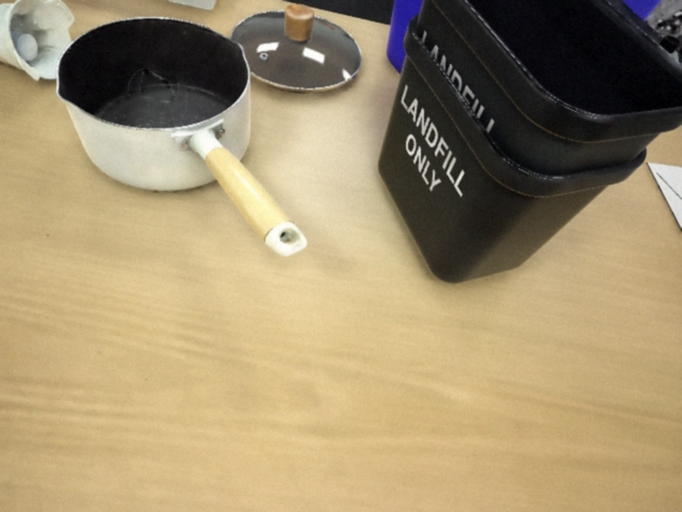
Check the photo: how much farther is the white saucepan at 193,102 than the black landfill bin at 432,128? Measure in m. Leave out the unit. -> 0.143
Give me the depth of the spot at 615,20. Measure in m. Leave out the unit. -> 0.311
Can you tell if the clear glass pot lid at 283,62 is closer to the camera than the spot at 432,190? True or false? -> false
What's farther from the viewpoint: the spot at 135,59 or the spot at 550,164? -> spot at 135,59
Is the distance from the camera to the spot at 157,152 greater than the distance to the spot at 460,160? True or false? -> true
